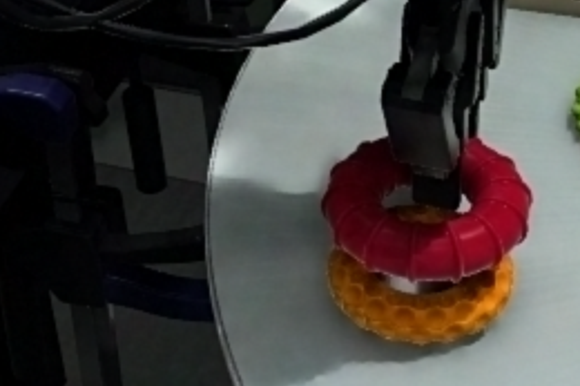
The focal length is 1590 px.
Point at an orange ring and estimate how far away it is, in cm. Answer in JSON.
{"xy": [416, 317], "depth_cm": 73.0}
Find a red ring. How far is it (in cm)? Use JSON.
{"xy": [349, 184], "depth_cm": 73.5}
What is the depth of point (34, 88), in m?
0.879
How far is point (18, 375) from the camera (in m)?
1.047
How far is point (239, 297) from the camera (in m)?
0.778
